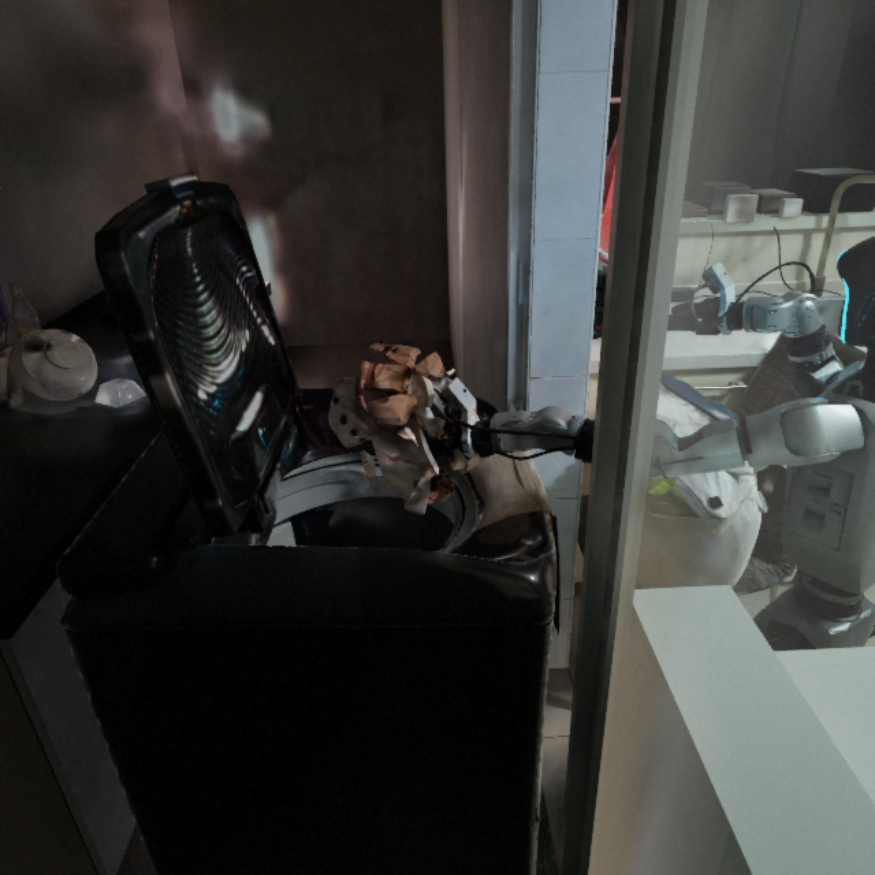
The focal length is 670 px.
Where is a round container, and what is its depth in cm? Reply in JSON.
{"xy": [54, 378], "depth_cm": 171.1}
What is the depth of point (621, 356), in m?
0.666
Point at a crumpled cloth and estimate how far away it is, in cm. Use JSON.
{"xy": [382, 413], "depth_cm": 97.0}
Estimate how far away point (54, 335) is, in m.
1.742
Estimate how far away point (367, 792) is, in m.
1.011
